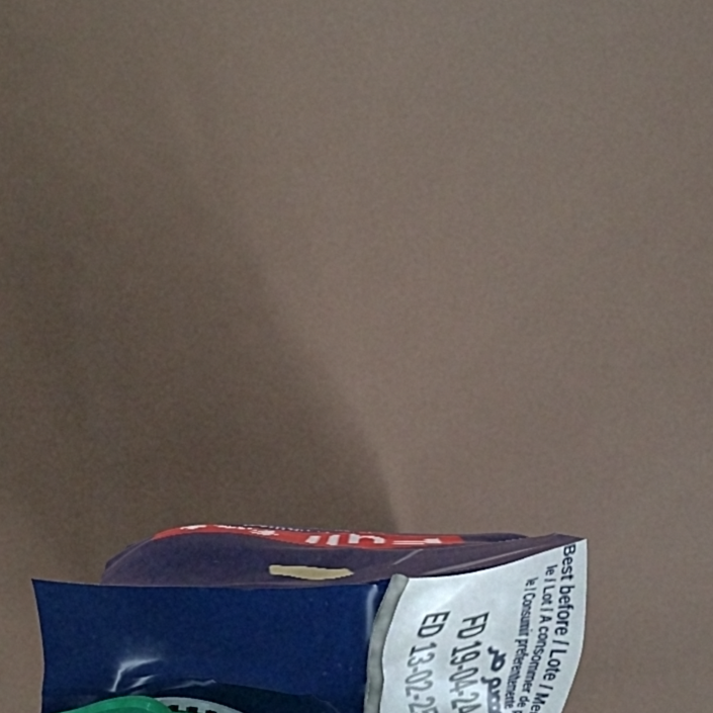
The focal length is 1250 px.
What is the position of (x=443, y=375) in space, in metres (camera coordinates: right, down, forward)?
(0.027, 0.006, 0.391)

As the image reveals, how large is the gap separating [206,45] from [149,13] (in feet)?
0.07

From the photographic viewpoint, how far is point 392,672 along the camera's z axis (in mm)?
125

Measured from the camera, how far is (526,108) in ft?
1.31

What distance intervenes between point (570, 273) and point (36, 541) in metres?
0.19

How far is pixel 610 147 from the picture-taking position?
39.8 cm

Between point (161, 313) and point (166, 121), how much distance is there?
0.201 ft

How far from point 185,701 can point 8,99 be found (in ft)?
1.02

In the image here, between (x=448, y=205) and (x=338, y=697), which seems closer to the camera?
(x=338, y=697)

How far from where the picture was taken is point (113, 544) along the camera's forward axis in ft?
1.27

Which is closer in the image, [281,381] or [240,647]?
[240,647]

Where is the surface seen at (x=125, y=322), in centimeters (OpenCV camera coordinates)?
(-7.2, -1.1, 39.5)

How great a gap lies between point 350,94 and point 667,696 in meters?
0.21

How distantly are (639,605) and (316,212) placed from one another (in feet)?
0.52

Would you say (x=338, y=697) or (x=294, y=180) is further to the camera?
(x=294, y=180)

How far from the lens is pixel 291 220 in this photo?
1.304 feet

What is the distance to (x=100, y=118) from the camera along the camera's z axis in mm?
403

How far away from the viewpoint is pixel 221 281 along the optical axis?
39.6 centimetres

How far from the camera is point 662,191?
39.6 centimetres

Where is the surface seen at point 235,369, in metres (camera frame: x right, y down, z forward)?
(-0.038, 0.004, 0.392)

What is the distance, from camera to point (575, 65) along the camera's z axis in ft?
1.32
